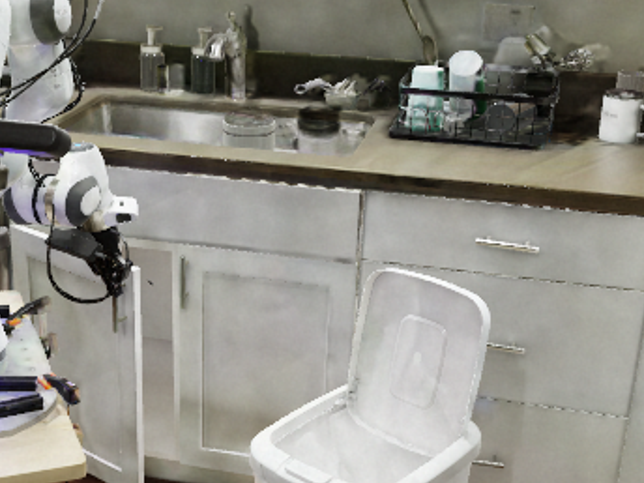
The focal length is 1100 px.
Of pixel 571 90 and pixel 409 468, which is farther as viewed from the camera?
pixel 571 90

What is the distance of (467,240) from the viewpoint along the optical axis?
2.345 metres

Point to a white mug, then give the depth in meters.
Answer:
[626,117], 2.564 meters

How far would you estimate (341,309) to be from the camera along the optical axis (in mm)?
2457

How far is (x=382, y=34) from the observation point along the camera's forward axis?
288.6 centimetres

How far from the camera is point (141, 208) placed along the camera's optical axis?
2.471 meters

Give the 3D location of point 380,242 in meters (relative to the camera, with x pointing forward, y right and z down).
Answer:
(2.388, 0.126, 0.003)

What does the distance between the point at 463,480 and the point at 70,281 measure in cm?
101.7

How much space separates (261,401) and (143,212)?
526mm

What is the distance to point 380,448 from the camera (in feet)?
7.085

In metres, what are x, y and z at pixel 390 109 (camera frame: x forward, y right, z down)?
(2.839, 0.171, -0.333)

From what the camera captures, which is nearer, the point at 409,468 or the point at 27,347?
the point at 27,347

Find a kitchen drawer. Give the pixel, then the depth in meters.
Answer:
(558, 244), 2.306 meters

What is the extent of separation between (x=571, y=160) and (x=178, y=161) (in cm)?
85.6

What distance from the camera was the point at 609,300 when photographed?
232.0cm

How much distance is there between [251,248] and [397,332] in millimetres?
488

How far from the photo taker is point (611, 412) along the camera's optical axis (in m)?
2.402

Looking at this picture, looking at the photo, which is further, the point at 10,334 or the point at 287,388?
the point at 287,388

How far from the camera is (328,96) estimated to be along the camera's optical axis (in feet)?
9.202
